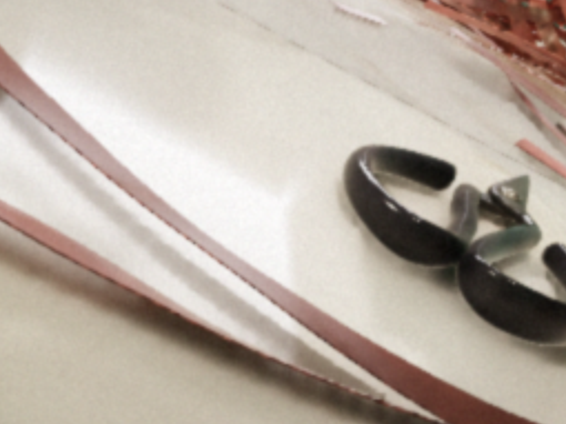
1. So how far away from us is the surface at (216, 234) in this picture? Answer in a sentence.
The camera sees the surface at (216, 234) at a depth of 21 cm.
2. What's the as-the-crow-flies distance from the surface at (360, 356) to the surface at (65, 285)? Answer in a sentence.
The surface at (360, 356) and the surface at (65, 285) sit about 6 cm from each other.
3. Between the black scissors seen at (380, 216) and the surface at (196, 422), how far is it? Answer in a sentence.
The distance from the surface at (196, 422) to the black scissors seen at (380, 216) is 12 cm.
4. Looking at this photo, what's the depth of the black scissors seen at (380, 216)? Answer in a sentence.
Looking through the camera, the black scissors seen at (380, 216) is about 25 cm away.
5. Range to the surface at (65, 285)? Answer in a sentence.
The distance between the lens and the surface at (65, 285) is 16 cm.
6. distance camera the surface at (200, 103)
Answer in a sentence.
The range from the camera to the surface at (200, 103) is 28 cm.
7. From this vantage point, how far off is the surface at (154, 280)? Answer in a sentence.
Measured from the camera, the surface at (154, 280) is 18 cm away.
